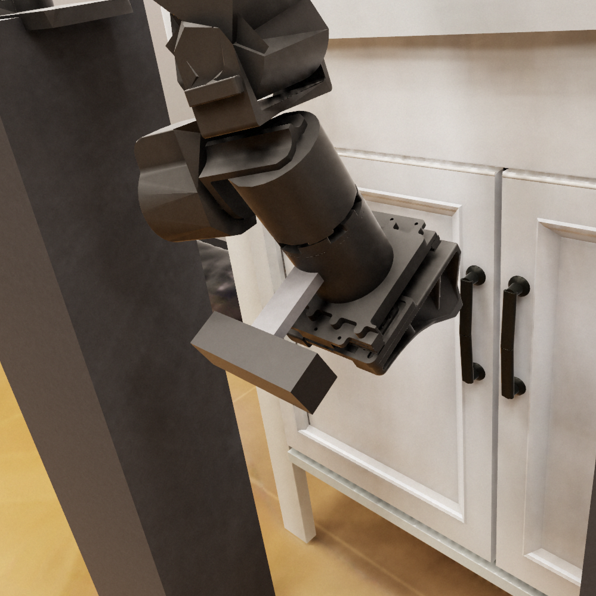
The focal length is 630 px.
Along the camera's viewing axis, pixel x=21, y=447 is 1272 millimeters out.
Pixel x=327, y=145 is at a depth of 329 millimeters.
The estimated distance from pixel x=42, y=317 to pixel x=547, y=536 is 496 millimeters.
